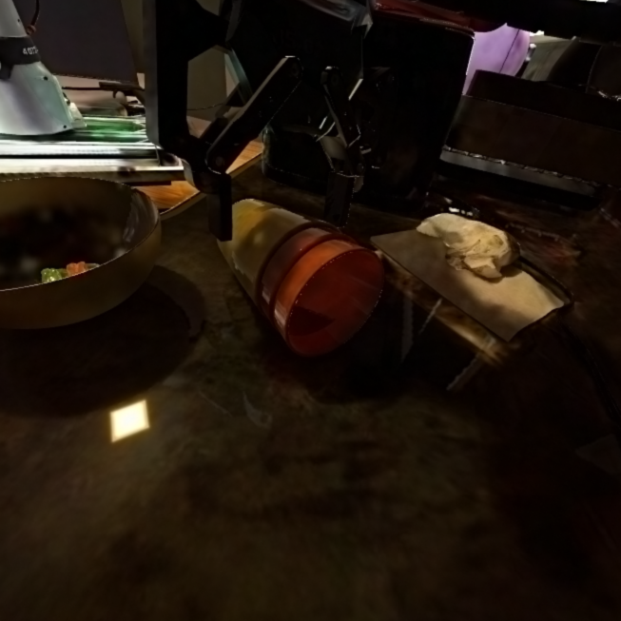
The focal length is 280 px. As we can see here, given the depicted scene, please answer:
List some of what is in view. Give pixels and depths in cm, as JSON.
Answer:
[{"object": "crumpled tissue", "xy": [499, 249], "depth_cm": 27.5}, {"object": "plastic container", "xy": [328, 289], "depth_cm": 21.5}, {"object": "dark rectangular container", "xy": [598, 144], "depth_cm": 36.7}, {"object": "flat rectangular sheet", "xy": [423, 259], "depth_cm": 29.2}, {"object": "long rectangular container", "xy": [569, 105], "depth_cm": 35.5}]

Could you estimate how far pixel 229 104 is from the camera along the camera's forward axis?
0.146 meters

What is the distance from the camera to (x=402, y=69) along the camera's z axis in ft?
0.873

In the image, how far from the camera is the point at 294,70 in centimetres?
12.9

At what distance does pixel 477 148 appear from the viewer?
411 mm

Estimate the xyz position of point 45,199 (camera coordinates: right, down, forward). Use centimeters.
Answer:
(-18.6, -8.1, 20.1)

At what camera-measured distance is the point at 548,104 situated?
36.0 centimetres

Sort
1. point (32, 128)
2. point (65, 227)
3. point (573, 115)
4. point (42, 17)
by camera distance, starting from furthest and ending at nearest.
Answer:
point (42, 17)
point (32, 128)
point (573, 115)
point (65, 227)

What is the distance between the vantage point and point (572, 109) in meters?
0.357

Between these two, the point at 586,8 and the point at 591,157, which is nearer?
the point at 586,8

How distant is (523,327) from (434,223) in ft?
0.497

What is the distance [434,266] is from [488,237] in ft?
0.236

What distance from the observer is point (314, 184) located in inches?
14.01

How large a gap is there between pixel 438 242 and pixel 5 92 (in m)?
0.754

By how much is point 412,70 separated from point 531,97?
9.28 inches

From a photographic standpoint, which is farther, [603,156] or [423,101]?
[603,156]

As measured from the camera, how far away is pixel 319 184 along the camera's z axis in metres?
0.353

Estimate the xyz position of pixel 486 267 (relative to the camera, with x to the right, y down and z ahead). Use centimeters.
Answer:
(17.8, -4.6, 27.1)
